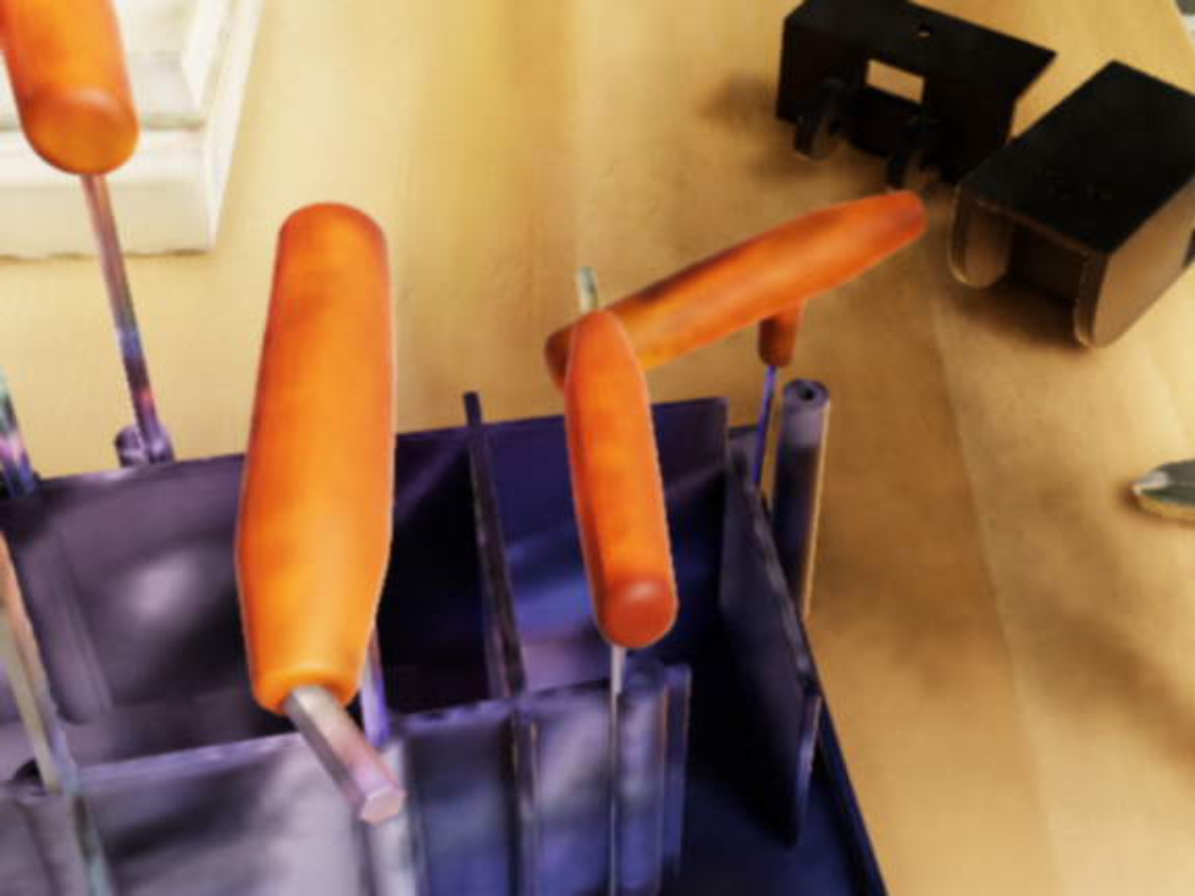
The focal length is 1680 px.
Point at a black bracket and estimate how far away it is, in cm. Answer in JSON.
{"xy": [988, 73], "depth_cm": 48.2}
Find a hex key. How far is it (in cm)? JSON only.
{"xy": [830, 235], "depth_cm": 30.0}
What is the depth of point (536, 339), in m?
0.441
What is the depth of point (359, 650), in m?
0.180
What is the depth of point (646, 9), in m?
0.563
